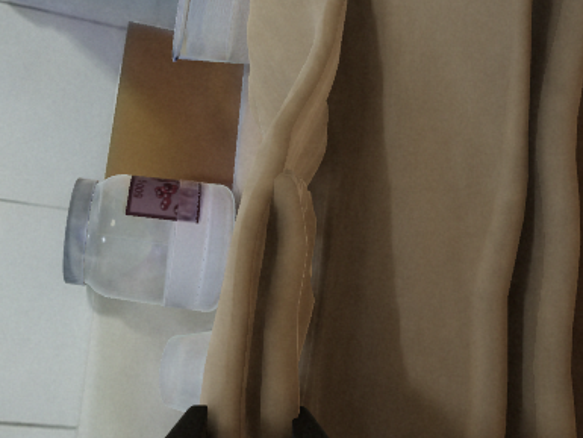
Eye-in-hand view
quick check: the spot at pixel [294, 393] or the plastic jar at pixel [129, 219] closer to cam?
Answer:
The spot at pixel [294, 393] is closer.
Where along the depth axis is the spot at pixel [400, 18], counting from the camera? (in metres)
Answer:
Depth: 0.167 m.
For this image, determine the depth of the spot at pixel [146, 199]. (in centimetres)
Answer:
The spot at pixel [146, 199] sits about 63.3 cm away.
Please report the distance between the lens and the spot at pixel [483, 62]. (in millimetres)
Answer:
Somewhere near 118 mm.
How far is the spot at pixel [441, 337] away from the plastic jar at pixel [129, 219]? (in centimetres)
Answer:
About 54.0 cm apart.
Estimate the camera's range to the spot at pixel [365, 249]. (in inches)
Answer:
I'd say 7.1 in.
